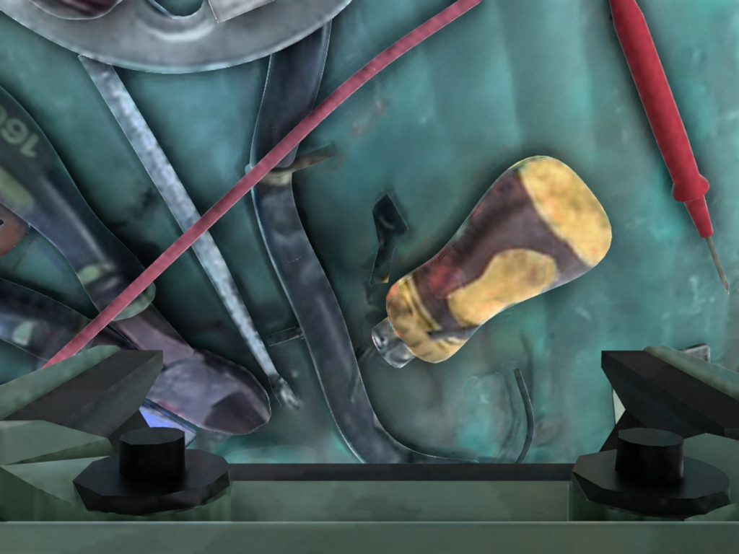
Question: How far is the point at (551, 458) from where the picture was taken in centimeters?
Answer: 28.0 cm

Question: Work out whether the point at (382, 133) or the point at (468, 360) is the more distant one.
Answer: the point at (468, 360)

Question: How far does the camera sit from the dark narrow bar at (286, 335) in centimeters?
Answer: 23.9 cm

